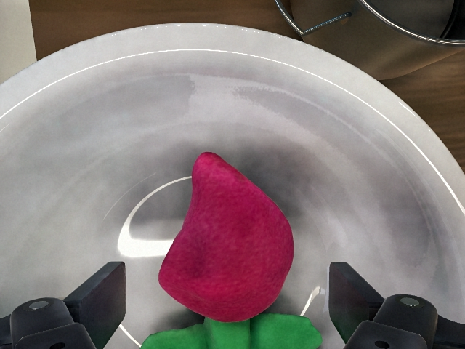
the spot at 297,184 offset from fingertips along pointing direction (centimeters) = 3.2
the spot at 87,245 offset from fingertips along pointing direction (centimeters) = 3.2
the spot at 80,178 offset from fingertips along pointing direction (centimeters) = 1.7
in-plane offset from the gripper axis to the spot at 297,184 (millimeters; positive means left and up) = -34, +37
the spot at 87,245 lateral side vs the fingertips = left
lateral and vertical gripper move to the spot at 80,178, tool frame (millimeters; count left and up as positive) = +69, +41
